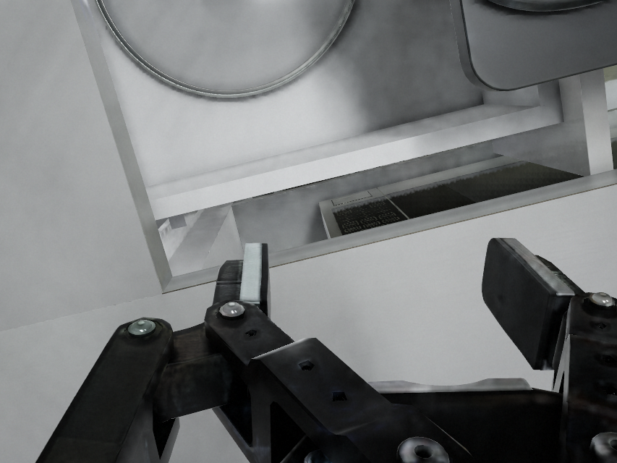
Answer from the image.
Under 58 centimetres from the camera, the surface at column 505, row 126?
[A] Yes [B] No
[A]

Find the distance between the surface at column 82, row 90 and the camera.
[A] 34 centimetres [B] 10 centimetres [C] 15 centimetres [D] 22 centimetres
[A]

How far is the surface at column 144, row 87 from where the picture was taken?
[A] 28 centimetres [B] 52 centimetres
[B]

